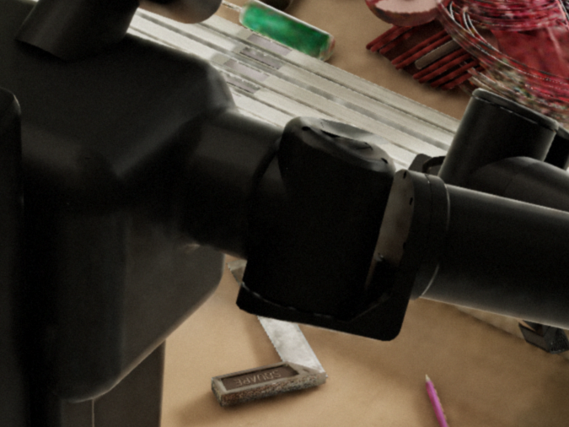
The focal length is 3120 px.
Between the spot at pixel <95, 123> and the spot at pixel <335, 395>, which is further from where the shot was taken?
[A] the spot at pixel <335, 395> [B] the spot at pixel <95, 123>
[A]
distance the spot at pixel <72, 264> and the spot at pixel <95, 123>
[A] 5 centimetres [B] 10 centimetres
[B]
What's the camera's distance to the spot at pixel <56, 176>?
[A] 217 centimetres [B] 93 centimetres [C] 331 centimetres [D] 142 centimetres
[A]
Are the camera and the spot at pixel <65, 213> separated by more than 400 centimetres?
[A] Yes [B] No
[B]
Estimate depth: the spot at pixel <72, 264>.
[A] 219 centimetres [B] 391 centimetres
[A]
